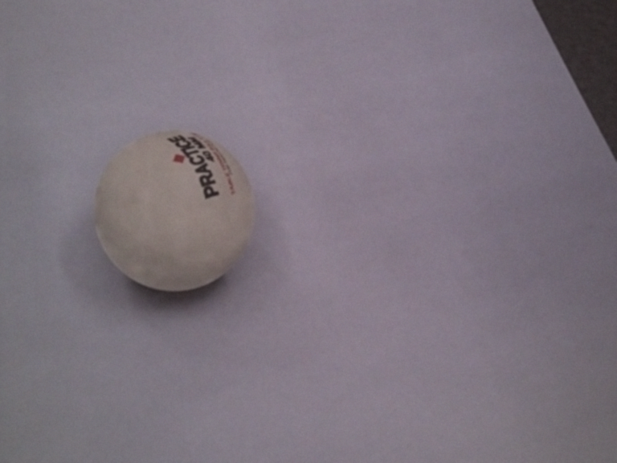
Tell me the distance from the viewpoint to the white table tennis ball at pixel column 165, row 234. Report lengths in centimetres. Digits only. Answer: 40.1
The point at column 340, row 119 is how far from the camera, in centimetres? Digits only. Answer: 48.0
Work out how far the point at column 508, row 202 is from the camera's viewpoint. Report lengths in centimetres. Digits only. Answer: 45.9
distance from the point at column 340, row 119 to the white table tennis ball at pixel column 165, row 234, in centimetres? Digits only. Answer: 9.6
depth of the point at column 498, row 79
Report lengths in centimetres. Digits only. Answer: 49.7
